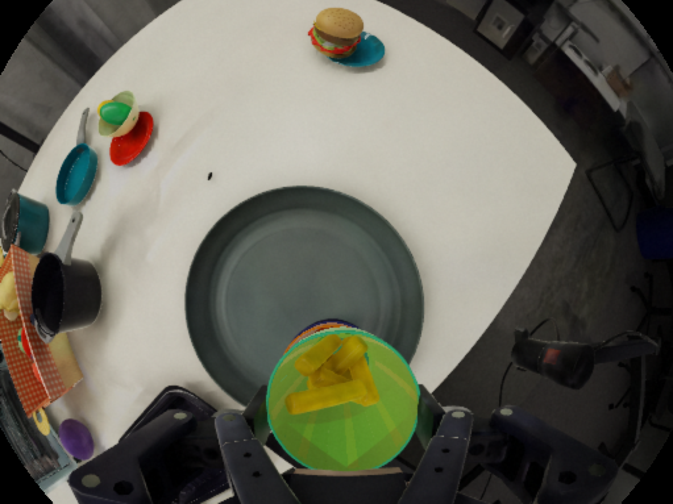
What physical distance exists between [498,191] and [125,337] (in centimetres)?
55.6

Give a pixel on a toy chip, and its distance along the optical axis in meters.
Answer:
[349,354], 0.154 meters

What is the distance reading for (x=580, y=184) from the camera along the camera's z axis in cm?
114.2

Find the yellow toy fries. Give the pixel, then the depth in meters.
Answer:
[372,396], 0.143 meters

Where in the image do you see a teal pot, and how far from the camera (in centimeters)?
(41, 228), 26.2 centimeters

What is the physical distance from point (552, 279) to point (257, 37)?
159.1cm

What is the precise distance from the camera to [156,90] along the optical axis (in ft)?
1.02

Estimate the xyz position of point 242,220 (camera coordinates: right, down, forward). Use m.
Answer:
(-0.102, -0.034, 0.272)

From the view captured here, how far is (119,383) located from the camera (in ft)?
0.87

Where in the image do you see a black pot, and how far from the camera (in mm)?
[55,287], 241 mm

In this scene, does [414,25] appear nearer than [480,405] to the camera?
Yes

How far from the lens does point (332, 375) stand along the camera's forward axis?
14.5 cm

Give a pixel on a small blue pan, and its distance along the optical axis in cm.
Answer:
[83, 155], 29.8 cm

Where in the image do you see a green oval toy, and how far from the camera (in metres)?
(112, 113), 0.242 metres

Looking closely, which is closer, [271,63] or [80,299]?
[80,299]

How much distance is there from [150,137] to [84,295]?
24.9 cm

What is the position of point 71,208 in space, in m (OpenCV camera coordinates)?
(-0.470, -0.077, 0.290)

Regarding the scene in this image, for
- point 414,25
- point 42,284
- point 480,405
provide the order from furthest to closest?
point 480,405 → point 414,25 → point 42,284

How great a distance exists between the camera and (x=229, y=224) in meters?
0.27

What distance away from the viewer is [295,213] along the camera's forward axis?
285 mm

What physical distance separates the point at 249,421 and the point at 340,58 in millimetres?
419

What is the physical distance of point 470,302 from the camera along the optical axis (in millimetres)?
286

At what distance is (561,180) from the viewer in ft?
1.01
